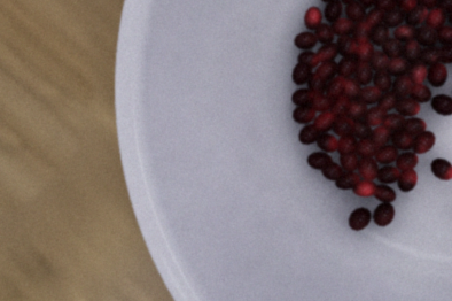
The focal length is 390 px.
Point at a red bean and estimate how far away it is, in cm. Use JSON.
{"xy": [381, 220], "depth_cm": 10.8}
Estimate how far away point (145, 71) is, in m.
0.080
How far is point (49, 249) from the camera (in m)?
0.133
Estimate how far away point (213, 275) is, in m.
0.080
